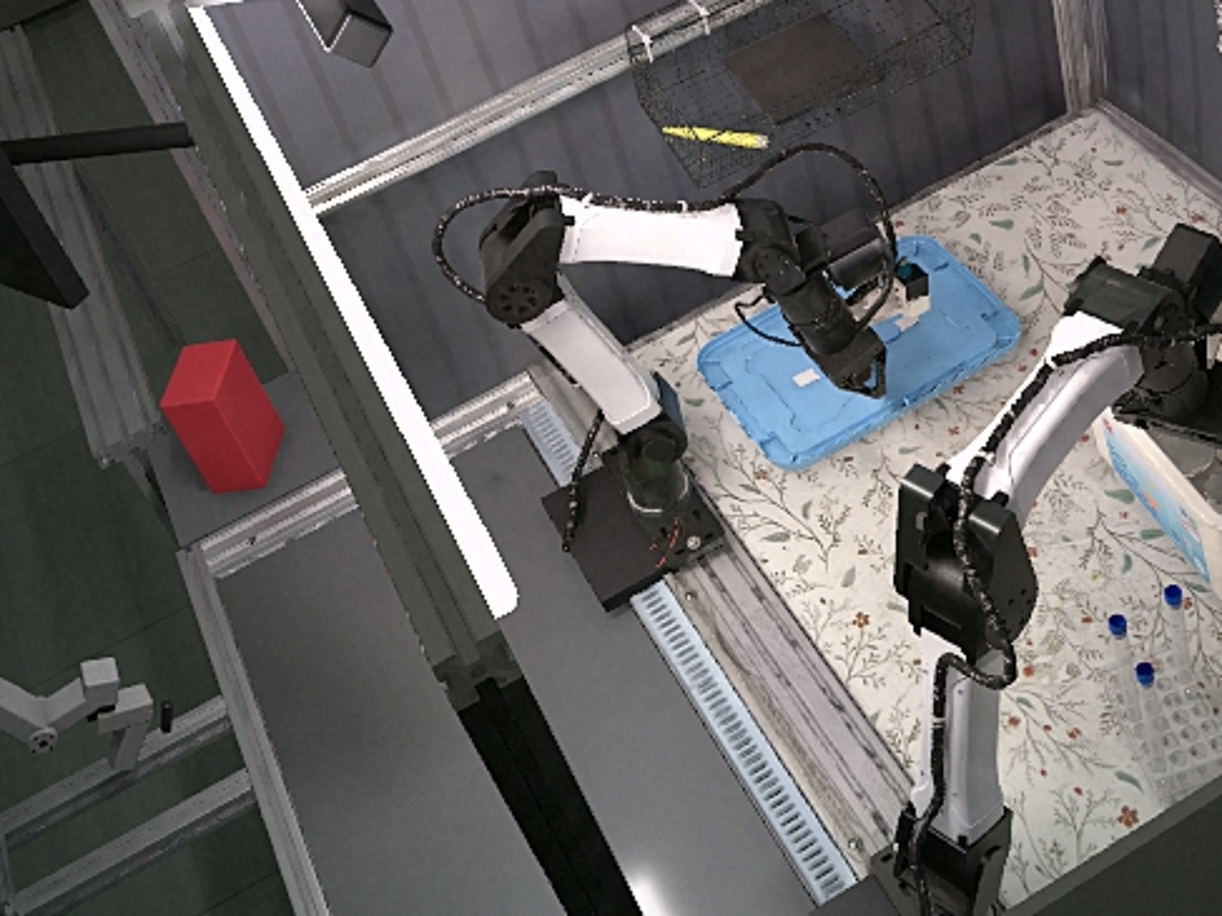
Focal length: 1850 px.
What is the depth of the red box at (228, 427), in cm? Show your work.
Real size ≈ 19.1 cm
Edges: (183, 346), (261, 486)
Apparent size = sqrt((261 - 183)^2 + (486 - 346)^2) = 160 px
Distance = focal length * real size / apparent size = 1850 * 19.1 / 160 = 220.8 cm
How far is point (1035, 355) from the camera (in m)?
2.102
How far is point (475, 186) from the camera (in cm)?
210.8
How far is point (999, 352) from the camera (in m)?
2.094
